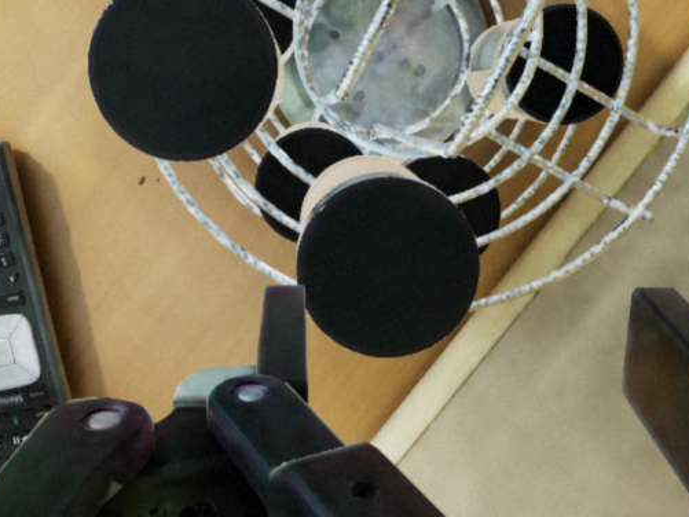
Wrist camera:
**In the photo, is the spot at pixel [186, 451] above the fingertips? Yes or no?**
no

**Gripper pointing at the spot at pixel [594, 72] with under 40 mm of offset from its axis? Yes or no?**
no

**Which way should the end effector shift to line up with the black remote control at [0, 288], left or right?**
left

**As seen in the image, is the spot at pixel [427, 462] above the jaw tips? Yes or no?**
no

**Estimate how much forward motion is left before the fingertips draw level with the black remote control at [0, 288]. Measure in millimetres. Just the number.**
251

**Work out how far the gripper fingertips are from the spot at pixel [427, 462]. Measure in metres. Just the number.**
0.248

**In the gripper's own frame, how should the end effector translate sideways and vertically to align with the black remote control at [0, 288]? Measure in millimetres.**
left: 169, down: 95

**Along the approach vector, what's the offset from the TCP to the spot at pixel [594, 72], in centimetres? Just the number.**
18.8

